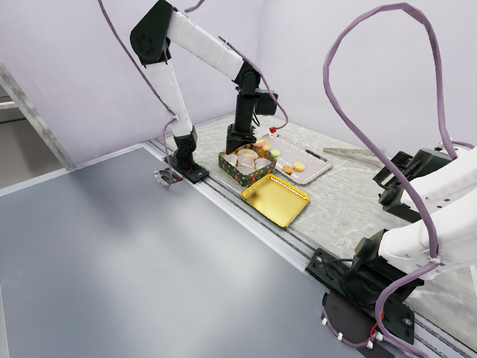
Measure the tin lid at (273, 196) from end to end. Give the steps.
Physical size ≈ 18.0 cm
Edge pixels: (254, 182), (297, 214)
Apparent size = √((297 − 254)² + (214 − 182)²) = 54 px
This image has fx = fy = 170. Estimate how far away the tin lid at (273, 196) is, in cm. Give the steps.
Depth = focal length × physical size / apparent size = 170 × 18.0 / 54 = 56.7 cm
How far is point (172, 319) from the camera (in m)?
0.316
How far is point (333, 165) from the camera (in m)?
0.745
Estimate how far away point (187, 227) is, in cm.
46.2
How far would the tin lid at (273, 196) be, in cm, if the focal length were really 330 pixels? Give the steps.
Depth = focal length × physical size / apparent size = 330 × 18.0 / 54 = 110.0 cm
